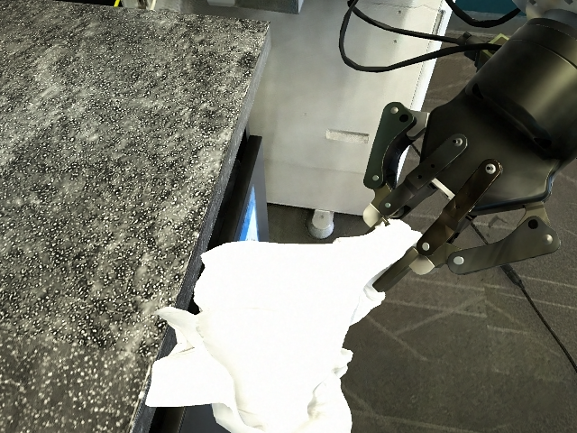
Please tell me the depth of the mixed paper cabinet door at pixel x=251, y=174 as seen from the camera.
I'd say 0.633 m.
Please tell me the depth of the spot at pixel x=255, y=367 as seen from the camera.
I'd say 0.251 m.
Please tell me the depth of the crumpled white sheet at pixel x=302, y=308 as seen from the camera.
I'd say 0.260 m.
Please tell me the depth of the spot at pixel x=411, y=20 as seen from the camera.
I'd say 0.837 m.
